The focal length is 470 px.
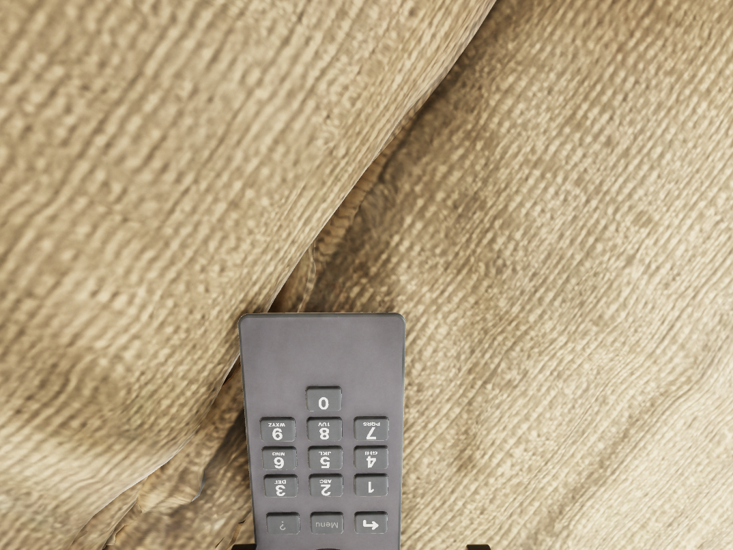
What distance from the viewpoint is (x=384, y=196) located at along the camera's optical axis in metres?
0.155

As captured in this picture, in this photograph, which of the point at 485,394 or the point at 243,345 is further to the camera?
the point at 485,394

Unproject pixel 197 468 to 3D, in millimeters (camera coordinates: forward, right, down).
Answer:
(151, -55, 63)

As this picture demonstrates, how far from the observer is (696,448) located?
176mm

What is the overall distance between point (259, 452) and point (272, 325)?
3.9cm

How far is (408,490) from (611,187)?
123 millimetres

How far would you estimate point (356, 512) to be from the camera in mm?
140

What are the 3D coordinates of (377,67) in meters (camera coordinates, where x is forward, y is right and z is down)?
(0.125, 0.003, -0.054)

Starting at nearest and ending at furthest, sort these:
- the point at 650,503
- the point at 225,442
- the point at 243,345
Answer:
the point at 243,345, the point at 225,442, the point at 650,503

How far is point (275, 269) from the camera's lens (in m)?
0.130

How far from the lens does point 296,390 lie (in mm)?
130

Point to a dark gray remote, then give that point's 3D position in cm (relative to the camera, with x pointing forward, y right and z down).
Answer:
(340, 496), at (13.9, -0.8, 6.6)

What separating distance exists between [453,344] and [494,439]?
0.038 metres

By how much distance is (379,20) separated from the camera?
0.122 m

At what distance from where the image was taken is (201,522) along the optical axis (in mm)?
158

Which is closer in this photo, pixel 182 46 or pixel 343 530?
pixel 182 46

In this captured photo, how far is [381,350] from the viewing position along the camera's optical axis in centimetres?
12.8

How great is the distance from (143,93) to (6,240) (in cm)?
4.5
